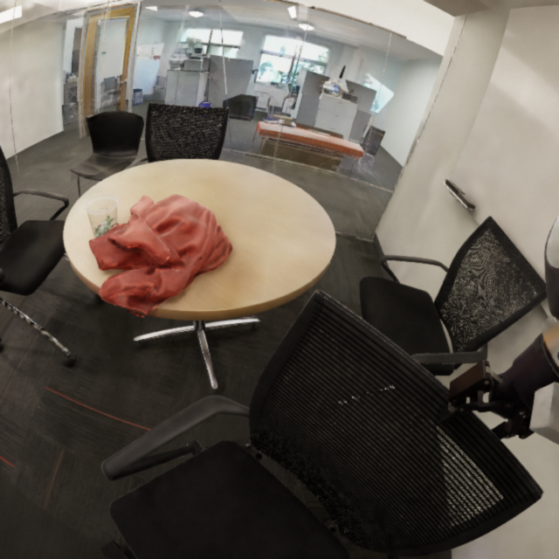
Q: Which is nearer in depth, the black chair at (389, 317) or the red cloth at (150, 254)?
A) the red cloth
B) the black chair
A: A
Q: Would the surface at (262, 194) be more than 250 centimeters from the camera in this shot?
A) No
B) Yes
A: A
Q: For this photo, is the surface at (512, 79) or the surface at (187, 512) closer to the camera?
A) the surface at (512, 79)
B) the surface at (187, 512)
A: B
